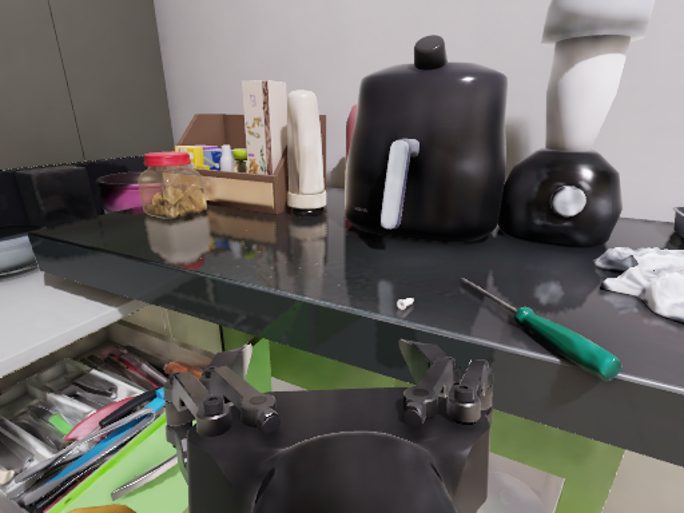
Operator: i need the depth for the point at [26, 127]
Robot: 881 millimetres
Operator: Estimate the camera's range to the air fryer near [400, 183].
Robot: 522 millimetres
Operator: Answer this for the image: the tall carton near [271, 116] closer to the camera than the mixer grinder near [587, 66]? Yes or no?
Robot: no
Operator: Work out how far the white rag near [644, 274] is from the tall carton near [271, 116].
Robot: 635 millimetres
